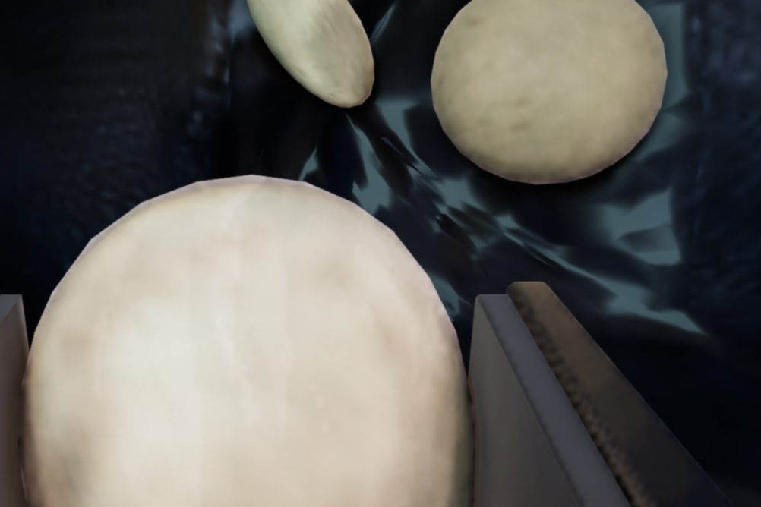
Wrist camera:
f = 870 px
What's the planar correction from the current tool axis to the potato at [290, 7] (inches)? right by 0.1 inches and up by 1.3 inches
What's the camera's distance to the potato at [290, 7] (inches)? 6.6 inches
